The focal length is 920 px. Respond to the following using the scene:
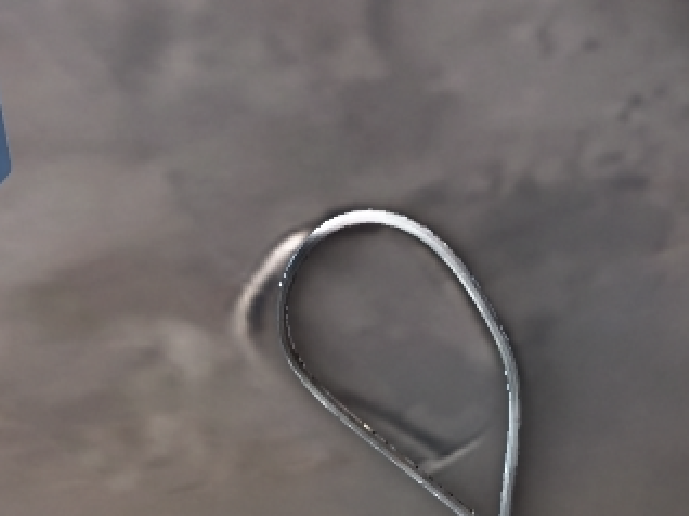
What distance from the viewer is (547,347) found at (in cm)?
46.2

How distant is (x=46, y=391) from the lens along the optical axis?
1.562 feet

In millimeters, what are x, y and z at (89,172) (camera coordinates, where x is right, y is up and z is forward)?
(-115, 40, 422)

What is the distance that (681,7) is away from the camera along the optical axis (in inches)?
15.06

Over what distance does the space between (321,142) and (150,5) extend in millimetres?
95

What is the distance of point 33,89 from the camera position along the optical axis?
405mm

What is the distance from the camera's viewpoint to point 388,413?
0.480 m

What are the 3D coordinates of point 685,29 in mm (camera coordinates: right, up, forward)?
(150, 100, 387)

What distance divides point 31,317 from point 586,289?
0.269 meters

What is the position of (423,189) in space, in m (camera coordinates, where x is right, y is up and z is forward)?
(0.037, 0.032, 0.424)

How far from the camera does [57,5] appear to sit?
15.25 inches

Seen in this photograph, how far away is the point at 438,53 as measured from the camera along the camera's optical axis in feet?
1.292

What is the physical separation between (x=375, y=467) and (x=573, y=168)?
19.1 centimetres

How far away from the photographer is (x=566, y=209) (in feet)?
1.401

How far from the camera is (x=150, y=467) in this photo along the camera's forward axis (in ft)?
1.630

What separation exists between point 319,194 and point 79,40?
125mm
